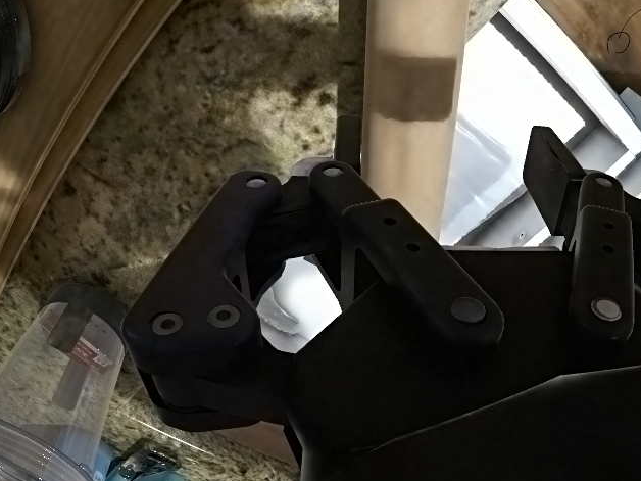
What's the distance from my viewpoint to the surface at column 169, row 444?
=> about 19.3 inches
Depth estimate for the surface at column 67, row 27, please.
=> about 7.9 inches
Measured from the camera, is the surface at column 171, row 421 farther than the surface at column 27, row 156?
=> no
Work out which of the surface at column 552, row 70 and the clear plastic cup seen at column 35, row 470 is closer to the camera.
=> the clear plastic cup seen at column 35, row 470
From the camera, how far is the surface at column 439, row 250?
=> about 3.5 inches
